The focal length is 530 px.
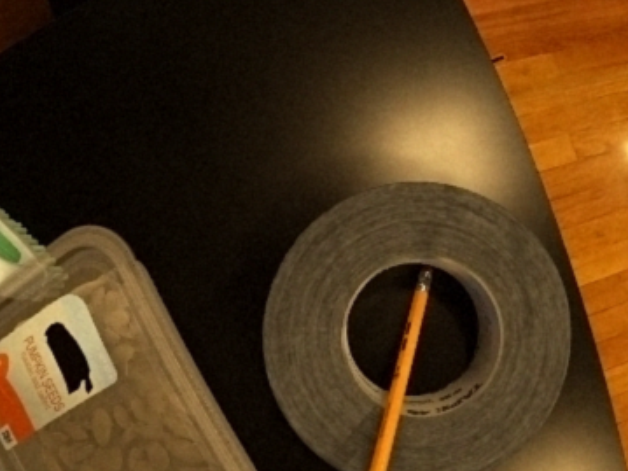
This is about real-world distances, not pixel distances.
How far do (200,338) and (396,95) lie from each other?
184 millimetres

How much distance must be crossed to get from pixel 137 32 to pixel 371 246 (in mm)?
220

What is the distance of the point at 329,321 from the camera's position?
24.9 cm

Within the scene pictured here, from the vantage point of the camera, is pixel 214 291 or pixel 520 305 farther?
pixel 214 291

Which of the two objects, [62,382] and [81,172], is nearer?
[62,382]

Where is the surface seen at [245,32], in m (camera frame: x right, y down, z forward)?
(-0.046, -0.130, 0.321)

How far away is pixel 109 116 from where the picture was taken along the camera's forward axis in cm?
32.3

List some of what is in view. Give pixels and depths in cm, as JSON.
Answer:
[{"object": "pencil", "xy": [389, 428], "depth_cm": 23.2}, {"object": "tape roll", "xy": [329, 380], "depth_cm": 24.7}]

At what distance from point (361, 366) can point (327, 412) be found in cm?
5.3

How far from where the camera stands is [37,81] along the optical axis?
0.332m

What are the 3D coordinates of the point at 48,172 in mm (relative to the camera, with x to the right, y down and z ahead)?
(-178, -48, 324)

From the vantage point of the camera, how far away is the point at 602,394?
10.95 inches

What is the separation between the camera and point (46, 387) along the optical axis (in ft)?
0.789

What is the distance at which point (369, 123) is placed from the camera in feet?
1.008

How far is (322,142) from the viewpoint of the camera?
0.309 meters

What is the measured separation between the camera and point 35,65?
13.15 inches

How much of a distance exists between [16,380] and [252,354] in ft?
0.447

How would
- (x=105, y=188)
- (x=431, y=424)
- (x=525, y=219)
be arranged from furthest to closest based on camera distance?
(x=105, y=188) → (x=525, y=219) → (x=431, y=424)
